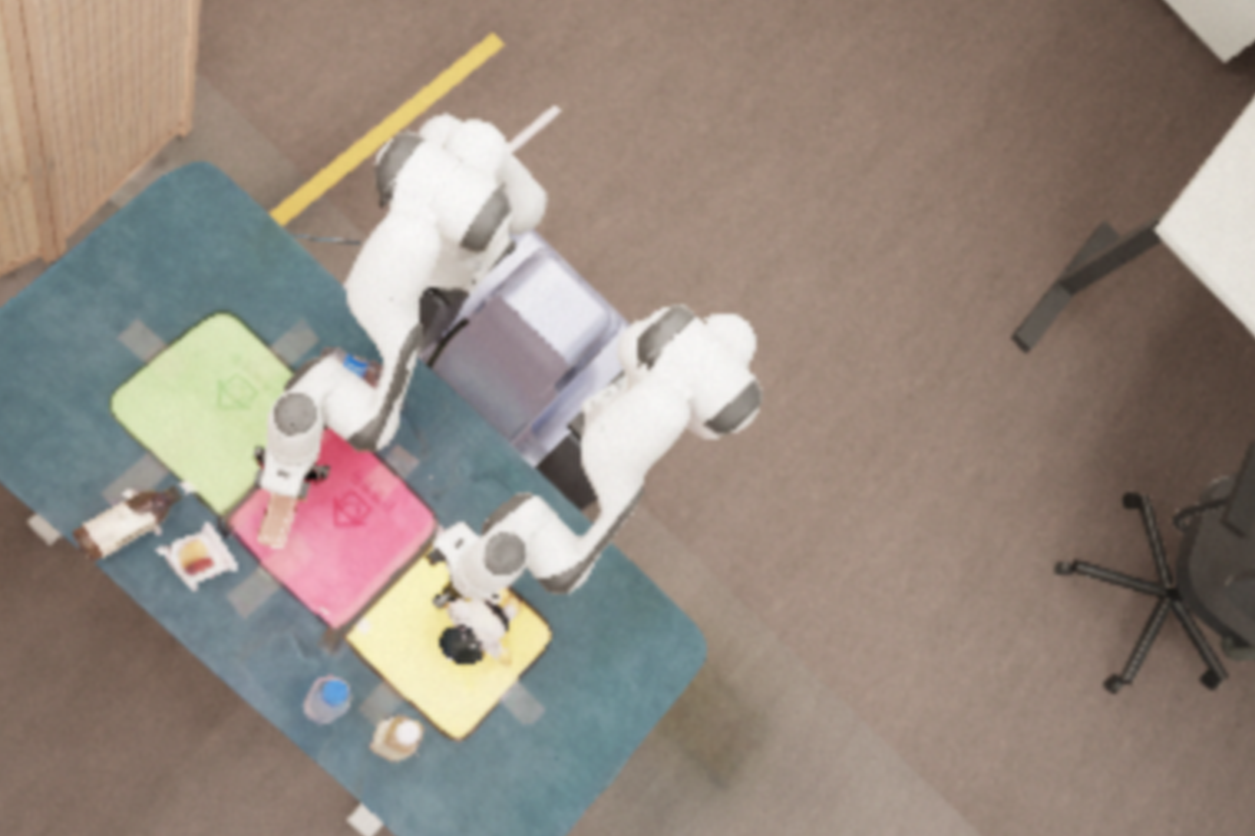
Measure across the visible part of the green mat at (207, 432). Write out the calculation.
True span ≈ 36.8 cm
Opposite edges: (201, 501), (218, 311)
Span in pixels = √((218 - 201)² + (501 - 311)²) = 191 px
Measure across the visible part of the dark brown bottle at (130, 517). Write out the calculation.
True span ≈ 17.8 cm
Opposite edges: (76, 542), (174, 498)
Span in pixels = √((174 - 76)² + (542 - 498)²) = 107 px
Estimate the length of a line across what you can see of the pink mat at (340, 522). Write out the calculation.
True span ≈ 44.2 cm
Opposite edges: (237, 613), (415, 458)
Span in pixels = √((415 - 237)² + (613 - 458)²) = 236 px
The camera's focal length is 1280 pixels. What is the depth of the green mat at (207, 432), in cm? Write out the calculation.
Depth = focal length · true span / span in pixels = 1280 · 36.8 / 191 = 246.6 cm
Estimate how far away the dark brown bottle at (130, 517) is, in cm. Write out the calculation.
Depth = focal length · true span / span in pixels = 1280 · 17.8 / 107 = 212.9 cm
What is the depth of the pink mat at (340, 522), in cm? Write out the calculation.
Depth = focal length · true span / span in pixels = 1280 · 44.2 / 236 = 239.7 cm
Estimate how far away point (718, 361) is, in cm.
190.5
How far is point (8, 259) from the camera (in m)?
2.954
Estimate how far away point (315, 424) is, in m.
2.021
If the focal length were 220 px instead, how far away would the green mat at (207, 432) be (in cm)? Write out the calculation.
Depth = focal length · true span / span in pixels = 220 · 36.8 / 191 = 42.4 cm
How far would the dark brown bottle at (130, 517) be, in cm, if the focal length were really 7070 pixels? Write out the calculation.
Depth = focal length · true span / span in pixels = 7070 · 17.8 / 107 = 1176.1 cm
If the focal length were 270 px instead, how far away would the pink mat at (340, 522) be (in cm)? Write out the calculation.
Depth = focal length · true span / span in pixels = 270 · 44.2 / 236 = 50.6 cm
